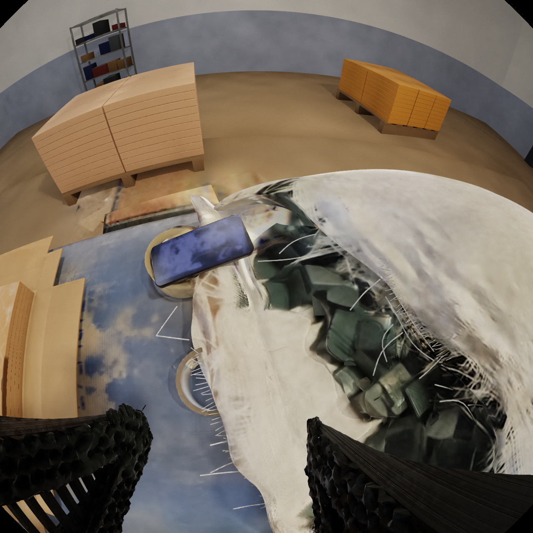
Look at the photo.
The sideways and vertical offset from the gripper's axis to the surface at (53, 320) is 35 cm left and 4 cm down.
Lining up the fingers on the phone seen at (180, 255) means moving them 11 cm left and 7 cm up.
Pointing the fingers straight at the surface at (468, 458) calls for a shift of 23 cm right and 16 cm down.
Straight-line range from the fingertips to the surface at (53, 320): 42 cm.
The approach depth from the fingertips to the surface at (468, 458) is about 8 cm.
